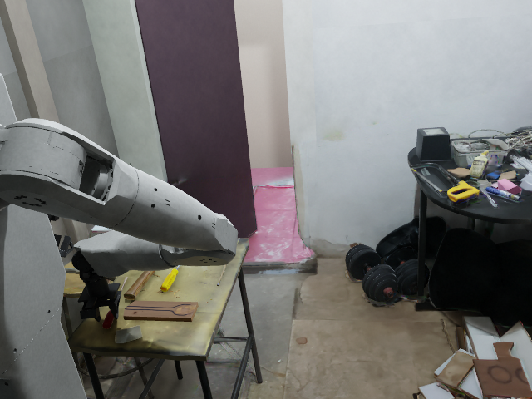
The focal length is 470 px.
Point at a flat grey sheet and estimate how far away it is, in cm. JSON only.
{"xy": [125, 337], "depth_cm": 130.9}
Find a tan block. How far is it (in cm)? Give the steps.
Pixel: (459, 365)
Edge pixels: (448, 362), (465, 376)
Span in the image = sqrt((465 - 448)^2 + (376 - 362)^2) = 22 px
Physical span ≈ 9.1 cm
Distance from the camera = focal length * physical span / span in the image = 470 * 9.1 / 22 = 194.4 cm
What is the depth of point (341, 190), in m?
2.66
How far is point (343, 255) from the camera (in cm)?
284.4
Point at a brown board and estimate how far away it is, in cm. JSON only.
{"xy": [497, 384], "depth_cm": 178.5}
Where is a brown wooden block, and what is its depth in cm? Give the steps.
Pixel: (160, 312)
Edge pixels: (124, 309), (196, 312)
Span in the image = sqrt((196 - 124)^2 + (312 - 309)^2) = 72 px
Physical span ≈ 22.1 cm
Distance from the camera = focal length * physical span / span in the image = 470 * 22.1 / 72 = 144.3 cm
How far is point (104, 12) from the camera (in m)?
2.35
